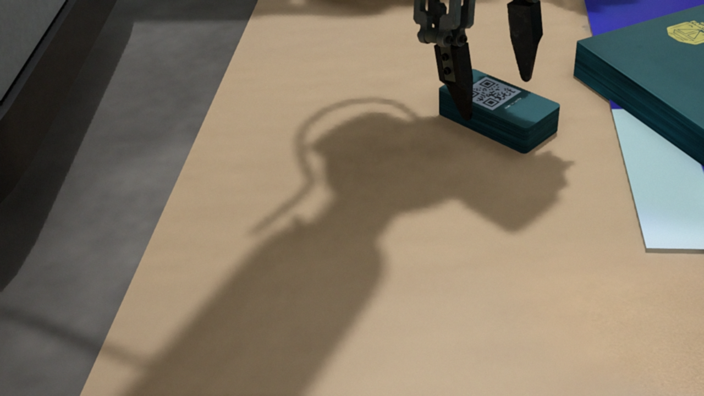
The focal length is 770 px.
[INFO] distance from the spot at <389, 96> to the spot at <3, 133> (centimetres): 28.8
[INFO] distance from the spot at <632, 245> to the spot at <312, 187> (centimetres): 21.1
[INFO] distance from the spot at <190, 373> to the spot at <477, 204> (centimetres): 21.1
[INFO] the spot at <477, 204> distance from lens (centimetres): 50.2
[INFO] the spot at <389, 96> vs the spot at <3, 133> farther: spot at <389, 96>
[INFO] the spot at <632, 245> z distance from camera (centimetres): 46.1
